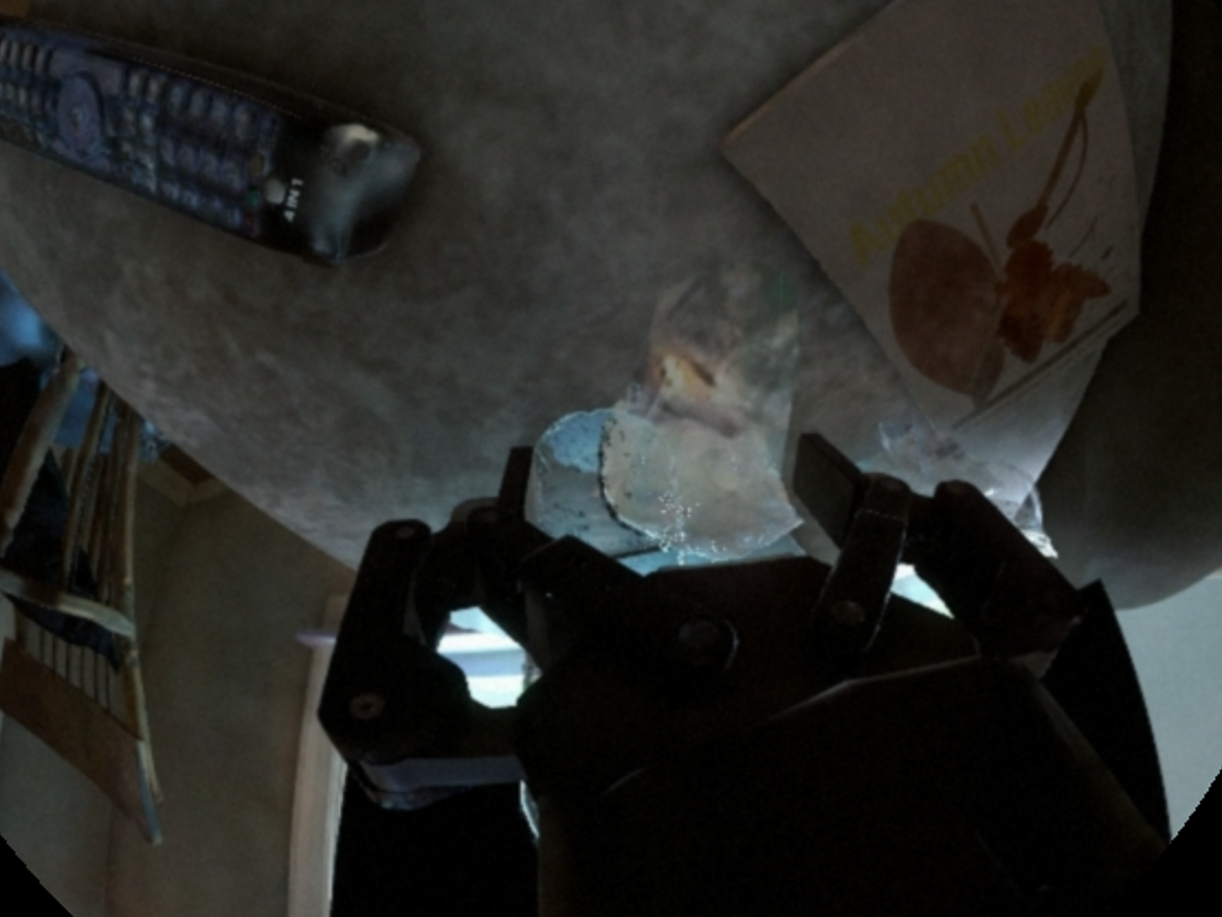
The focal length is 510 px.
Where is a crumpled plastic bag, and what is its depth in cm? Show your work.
Position in the image: (675, 425)
Edges: (694, 275), (700, 556)
Size in the image = sqrt((700 - 694)^2 + (556 - 275)^2) = 281 px
Actual size: about 9.3 cm
Depth = focal length * actual size / size in the image = 510 * 9.3 / 281 = 16.9 cm
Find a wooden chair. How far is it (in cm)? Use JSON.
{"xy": [108, 511], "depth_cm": 38.4}
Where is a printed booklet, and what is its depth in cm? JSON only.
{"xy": [1005, 205], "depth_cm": 13.1}
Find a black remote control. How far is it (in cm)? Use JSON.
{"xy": [148, 126], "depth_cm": 8.8}
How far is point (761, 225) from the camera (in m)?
0.153
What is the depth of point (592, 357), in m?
0.196
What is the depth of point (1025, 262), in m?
0.148
